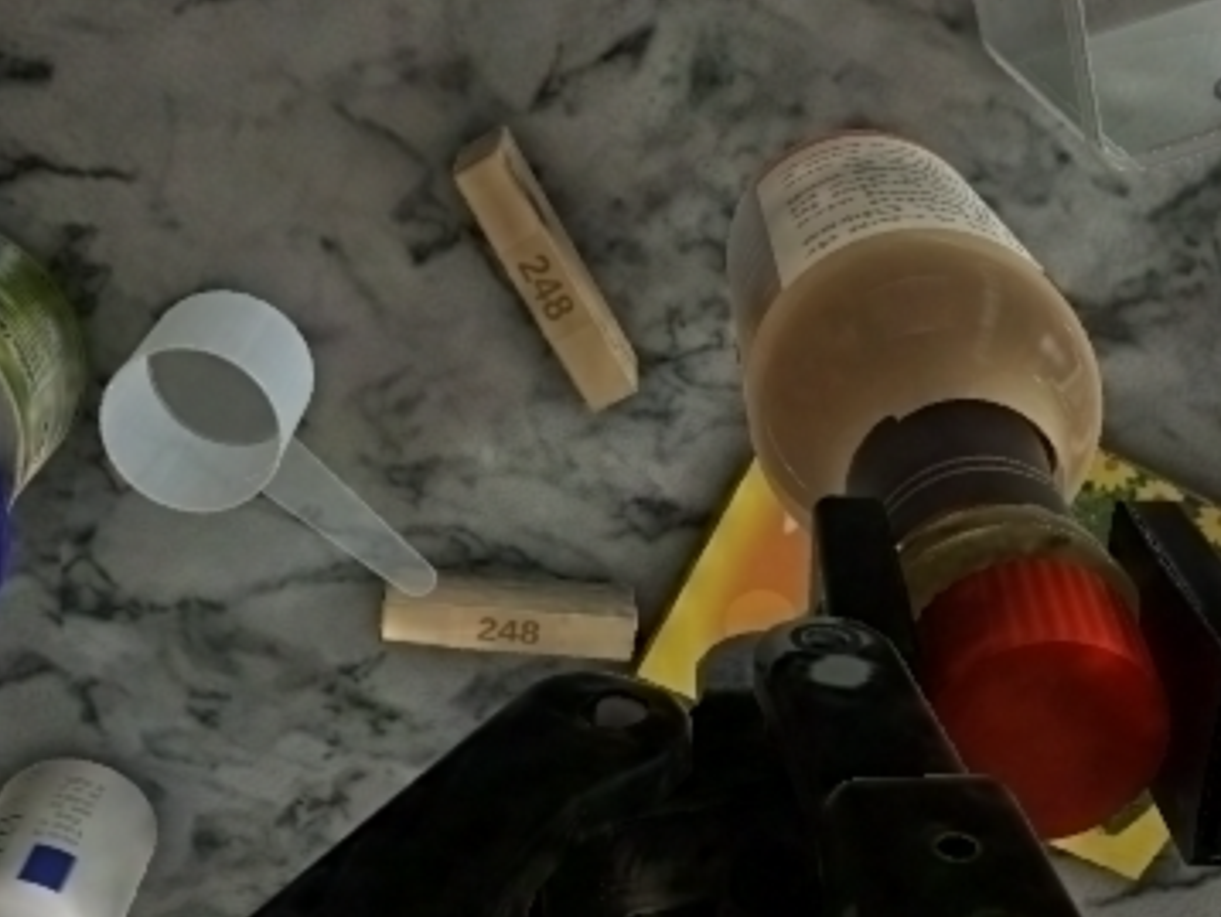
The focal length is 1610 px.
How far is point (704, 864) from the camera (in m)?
0.122
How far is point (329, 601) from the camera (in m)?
0.498
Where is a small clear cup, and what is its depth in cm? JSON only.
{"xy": [240, 417], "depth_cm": 46.7}
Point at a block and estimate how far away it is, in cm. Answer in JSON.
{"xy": [506, 608], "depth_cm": 47.4}
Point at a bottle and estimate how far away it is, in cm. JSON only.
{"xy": [885, 247], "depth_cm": 21.1}
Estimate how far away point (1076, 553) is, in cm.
15.4
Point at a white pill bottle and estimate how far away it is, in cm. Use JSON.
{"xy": [76, 898], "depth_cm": 46.5}
